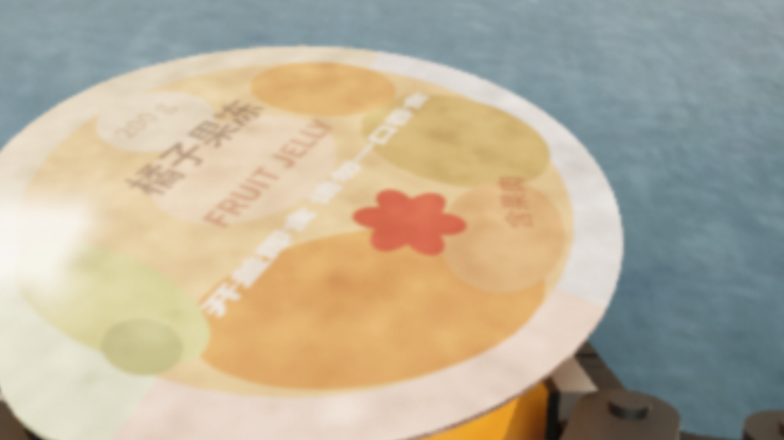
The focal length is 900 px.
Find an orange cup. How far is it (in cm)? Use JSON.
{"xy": [201, 348], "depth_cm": 10.2}
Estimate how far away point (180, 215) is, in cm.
12.1
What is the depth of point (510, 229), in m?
0.12
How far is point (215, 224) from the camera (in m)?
0.12
